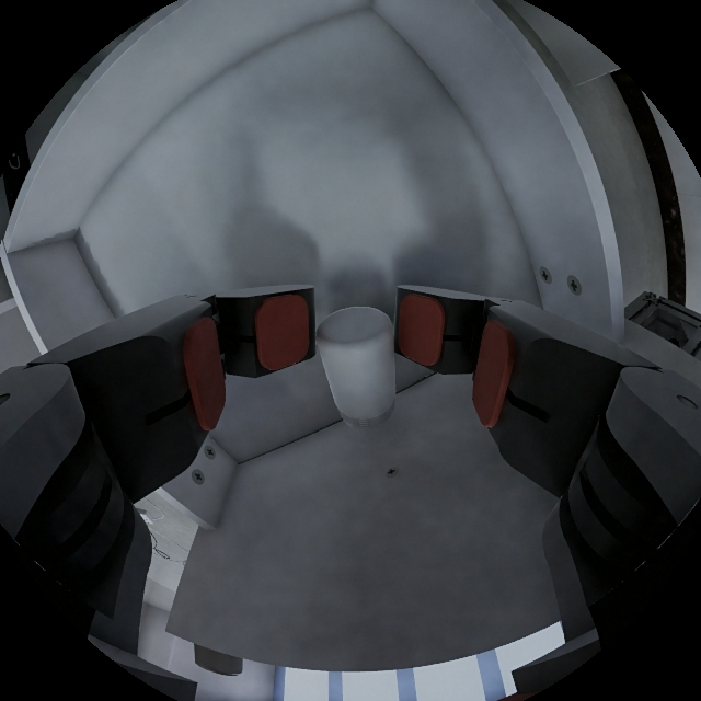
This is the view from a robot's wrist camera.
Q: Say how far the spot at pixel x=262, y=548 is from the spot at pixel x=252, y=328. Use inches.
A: Approximately 5.6 in.
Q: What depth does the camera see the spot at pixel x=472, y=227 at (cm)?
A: 15.7 cm or so.
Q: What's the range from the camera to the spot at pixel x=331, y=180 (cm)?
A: Around 14.4 cm.
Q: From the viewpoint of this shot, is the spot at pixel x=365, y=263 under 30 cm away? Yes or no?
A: yes
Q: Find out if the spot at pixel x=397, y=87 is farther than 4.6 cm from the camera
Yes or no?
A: yes
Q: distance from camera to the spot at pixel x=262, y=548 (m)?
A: I'd say 0.136 m.
